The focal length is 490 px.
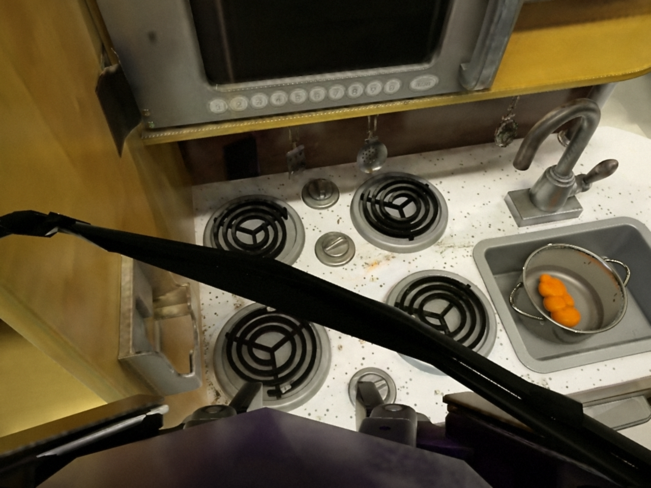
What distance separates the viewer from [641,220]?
26.60 inches

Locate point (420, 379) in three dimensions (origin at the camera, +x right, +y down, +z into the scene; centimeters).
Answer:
(10.7, 15.2, 54.5)

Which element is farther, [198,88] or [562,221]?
[562,221]

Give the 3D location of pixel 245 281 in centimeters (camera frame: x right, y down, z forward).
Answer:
(-1.3, 0.6, 8.1)

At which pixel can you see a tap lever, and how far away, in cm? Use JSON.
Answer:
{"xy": [605, 165], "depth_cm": 60.0}

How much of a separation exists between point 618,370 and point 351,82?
1.466ft

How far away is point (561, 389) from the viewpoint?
0.542m

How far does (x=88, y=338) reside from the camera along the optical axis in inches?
8.84

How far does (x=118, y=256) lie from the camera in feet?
0.958

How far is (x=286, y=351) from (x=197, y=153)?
289mm

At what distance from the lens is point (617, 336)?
650 mm

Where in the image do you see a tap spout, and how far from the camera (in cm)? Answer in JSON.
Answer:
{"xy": [551, 124], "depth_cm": 51.6}

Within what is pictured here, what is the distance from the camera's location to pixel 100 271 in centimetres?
25.6

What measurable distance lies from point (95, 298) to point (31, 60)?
112mm

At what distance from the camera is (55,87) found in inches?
9.26

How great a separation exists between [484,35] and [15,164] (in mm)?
326

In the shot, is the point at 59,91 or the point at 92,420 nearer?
the point at 92,420

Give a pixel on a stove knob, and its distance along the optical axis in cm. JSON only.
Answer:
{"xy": [317, 191], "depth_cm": 67.8}

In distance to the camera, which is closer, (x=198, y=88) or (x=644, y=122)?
(x=198, y=88)

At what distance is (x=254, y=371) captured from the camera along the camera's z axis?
1.734ft

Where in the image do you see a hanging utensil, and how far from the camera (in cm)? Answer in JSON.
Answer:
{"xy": [503, 130], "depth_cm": 66.0}
